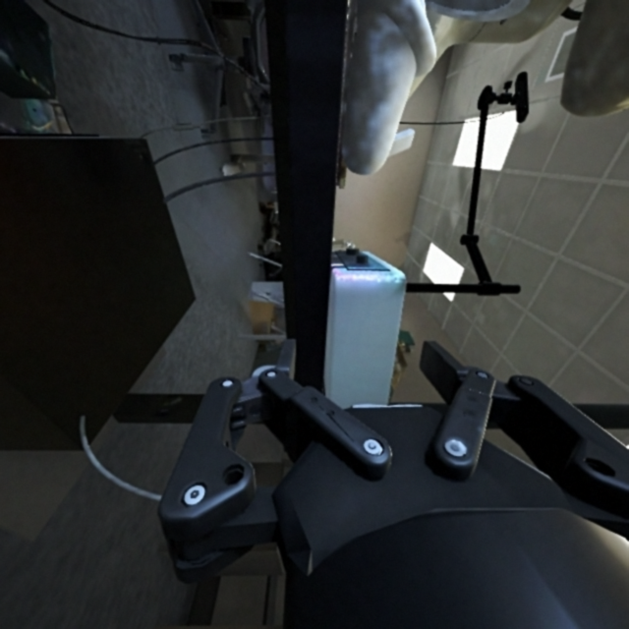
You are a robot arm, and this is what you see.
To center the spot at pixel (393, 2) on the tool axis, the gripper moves 0.4 inches right and 7.0 inches up.
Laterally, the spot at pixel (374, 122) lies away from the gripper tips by 0.3 inches right.
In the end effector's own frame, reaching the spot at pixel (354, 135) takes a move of 0.1 inches left, 5.2 inches up and 1.1 inches forward.
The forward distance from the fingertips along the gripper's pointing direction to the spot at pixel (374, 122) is 0.8 inches.
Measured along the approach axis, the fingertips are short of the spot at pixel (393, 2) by 0.3 inches.
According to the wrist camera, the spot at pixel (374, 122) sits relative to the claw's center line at 5.3 inches up.
